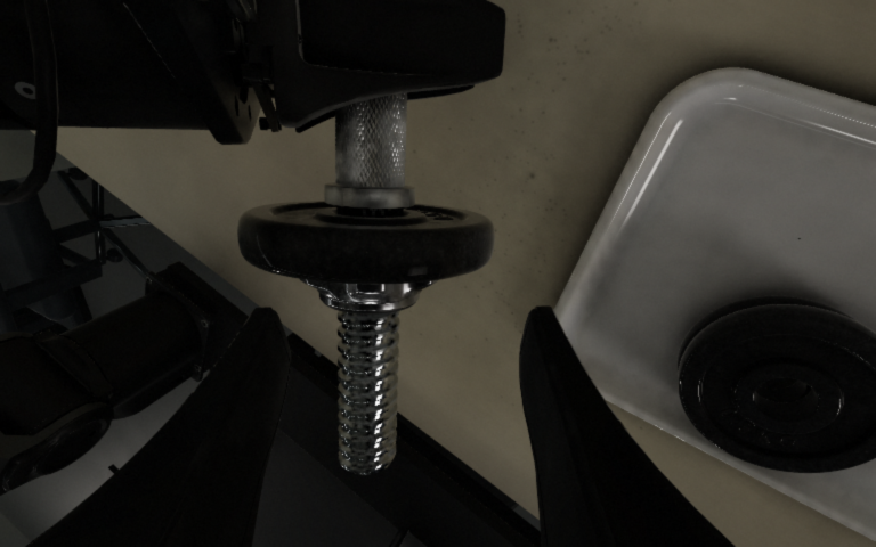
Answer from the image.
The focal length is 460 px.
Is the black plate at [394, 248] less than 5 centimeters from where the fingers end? yes
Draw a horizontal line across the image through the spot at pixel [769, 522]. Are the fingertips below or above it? above
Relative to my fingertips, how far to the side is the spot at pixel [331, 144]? 6.8 centimeters left
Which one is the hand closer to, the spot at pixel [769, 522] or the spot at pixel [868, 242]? the spot at pixel [868, 242]
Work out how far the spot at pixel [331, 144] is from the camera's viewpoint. 32.8 centimeters
